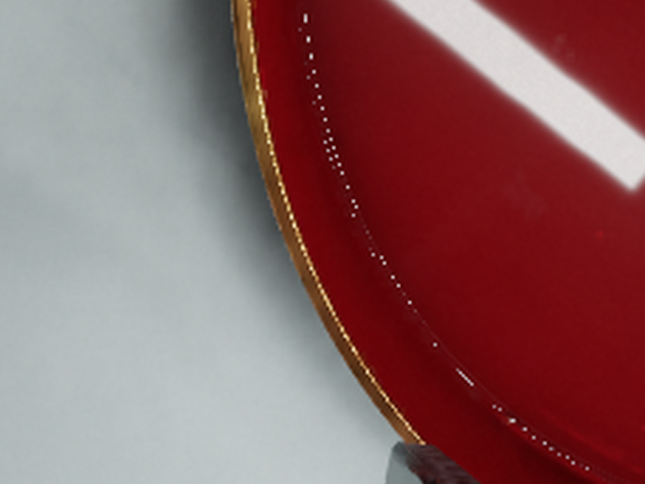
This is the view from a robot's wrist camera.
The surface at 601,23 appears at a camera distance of 21.5 cm.
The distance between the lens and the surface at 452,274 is 23.2 cm.
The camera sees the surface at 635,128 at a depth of 22.4 cm.
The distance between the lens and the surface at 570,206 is 22.9 cm.
